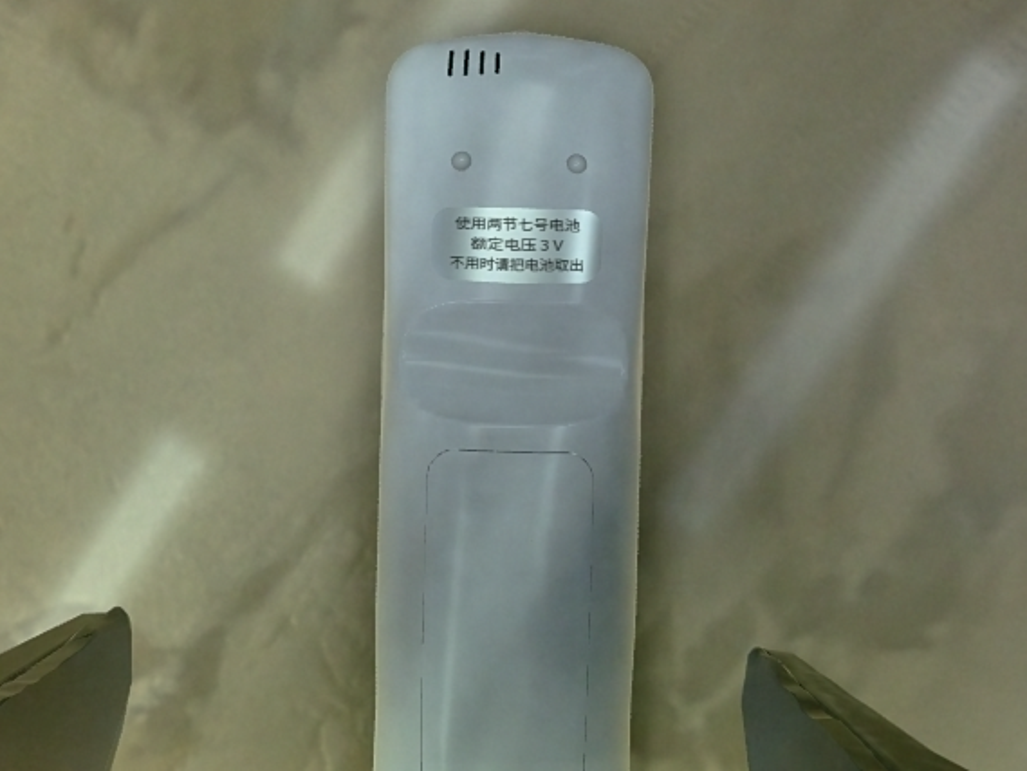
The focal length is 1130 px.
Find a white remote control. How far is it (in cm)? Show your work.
Pixel: (500, 318)
Edge pixels: (381, 399), (640, 404)
Size in the image = √((640 − 381)² + (404 − 399)²) = 259 px
Real size ≈ 4.4 cm
Distance from the camera = focal length × real size / size in the image = 1130 × 4.4 / 259 = 19.2 cm
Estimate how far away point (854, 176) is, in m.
0.20
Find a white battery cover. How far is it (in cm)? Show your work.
Pixel: (511, 603)
Edge pixels: (424, 609), (588, 614)
Size in the image = √((588 − 424)² + (614 − 609)²) = 164 px
Real size ≈ 2.7 cm
Distance from the camera = focal length × real size / size in the image = 1130 × 2.7 / 164 = 18.6 cm
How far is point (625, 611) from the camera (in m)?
0.19
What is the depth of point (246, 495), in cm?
20.8
